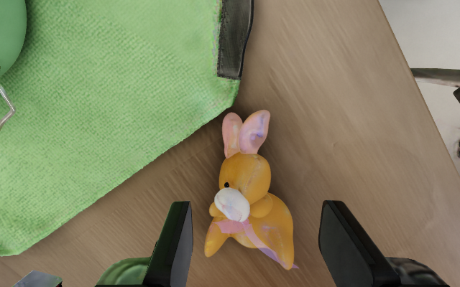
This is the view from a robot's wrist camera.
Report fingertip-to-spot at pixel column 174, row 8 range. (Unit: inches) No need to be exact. 4in
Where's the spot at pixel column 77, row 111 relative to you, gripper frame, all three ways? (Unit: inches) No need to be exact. left by 4in, then up by 1in, then forward by 2in
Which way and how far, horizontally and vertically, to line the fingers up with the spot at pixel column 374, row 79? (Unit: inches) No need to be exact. right by 3in, then up by 2in
